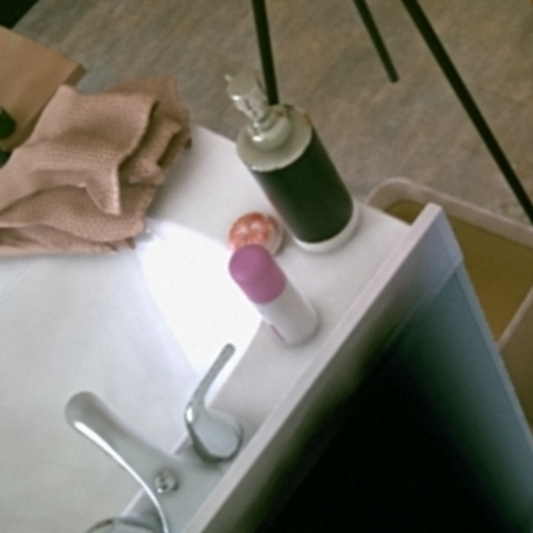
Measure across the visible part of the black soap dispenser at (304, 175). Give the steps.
Real size ≈ 6.3 cm
Edge pixels: (268, 199), (330, 159)
Size in the image = √((330 − 268)² + (199 − 159)²) = 74 px
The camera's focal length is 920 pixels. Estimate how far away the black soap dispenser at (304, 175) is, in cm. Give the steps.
Depth = focal length × real size ÷ size in the image = 920 × 6.3 ÷ 74 = 78.3 cm
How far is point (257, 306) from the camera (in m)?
0.747
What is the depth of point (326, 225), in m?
0.807
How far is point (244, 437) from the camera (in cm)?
75.4
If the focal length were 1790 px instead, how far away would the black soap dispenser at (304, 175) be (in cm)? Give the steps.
Depth = focal length × real size ÷ size in the image = 1790 × 6.3 ÷ 74 = 152.4 cm
